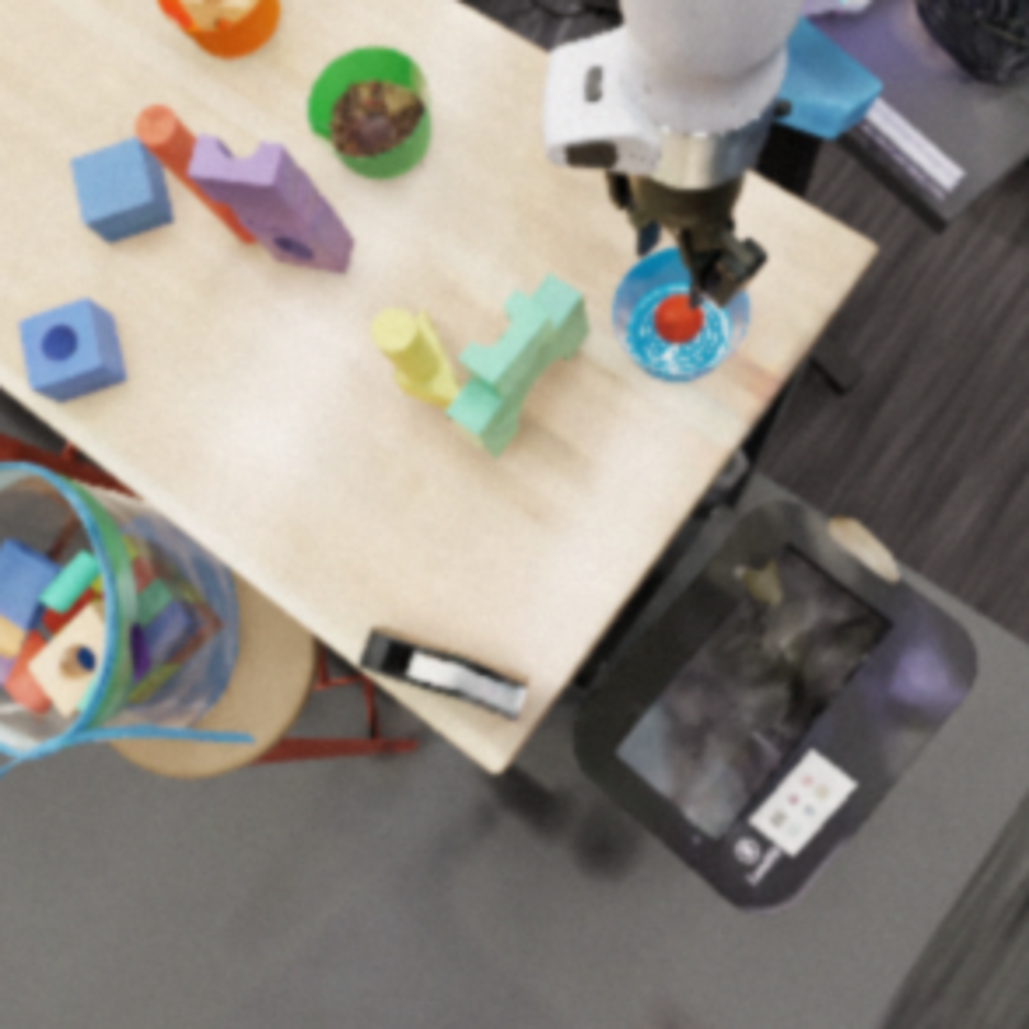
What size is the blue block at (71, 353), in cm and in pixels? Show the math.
True size ≈ 8.7 cm
Edges: (61, 304), (81, 395)
Apparent size = √((81 − 61)² + (395 − 304)²) = 93 px
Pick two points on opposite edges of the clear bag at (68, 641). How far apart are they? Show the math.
True size ≈ 31.3 cm
Edges: (36, 465), (86, 741)
Apparent size = √((86 − 36)² + (741 − 465)²) = 280 px
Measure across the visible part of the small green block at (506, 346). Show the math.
True size ≈ 7.9 cm
Edges: (476, 384), (539, 308)
Apparent size = √((539 − 476)² + (384 − 308)²) = 99 px
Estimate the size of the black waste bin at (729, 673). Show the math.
True size ≈ 47.8 cm
Edges: (661, 842), (876, 574)
Apparent size = √((876 − 661)² + (842 − 574)²) = 344 px
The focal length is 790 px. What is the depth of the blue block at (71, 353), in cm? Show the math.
Distance from the camera = focal length × true size / apparent size = 790 × 8.7 / 93 = 73.9 cm
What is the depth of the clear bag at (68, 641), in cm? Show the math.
Distance from the camera = focal length × true size / apparent size = 790 × 31.3 / 280 = 88.3 cm
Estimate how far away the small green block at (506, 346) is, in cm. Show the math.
Distance from the camera = focal length × true size / apparent size = 790 × 7.9 / 99 = 63.0 cm
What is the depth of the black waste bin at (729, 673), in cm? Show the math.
Distance from the camera = focal length × true size / apparent size = 790 × 47.8 / 344 = 109.8 cm
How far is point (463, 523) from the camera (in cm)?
73.7
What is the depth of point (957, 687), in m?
1.080
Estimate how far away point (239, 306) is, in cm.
79.4
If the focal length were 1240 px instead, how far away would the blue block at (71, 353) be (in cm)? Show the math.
Distance from the camera = focal length × true size / apparent size = 1240 × 8.7 / 93 = 116.0 cm
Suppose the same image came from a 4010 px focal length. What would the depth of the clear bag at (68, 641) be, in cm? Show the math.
Distance from the camera = focal length × true size / apparent size = 4010 × 31.3 / 280 = 448.3 cm
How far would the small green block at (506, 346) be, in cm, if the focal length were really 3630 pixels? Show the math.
Distance from the camera = focal length × true size / apparent size = 3630 × 7.9 / 99 = 289.7 cm
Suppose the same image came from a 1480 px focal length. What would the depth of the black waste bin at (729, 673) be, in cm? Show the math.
Distance from the camera = focal length × true size / apparent size = 1480 × 47.8 / 344 = 205.7 cm
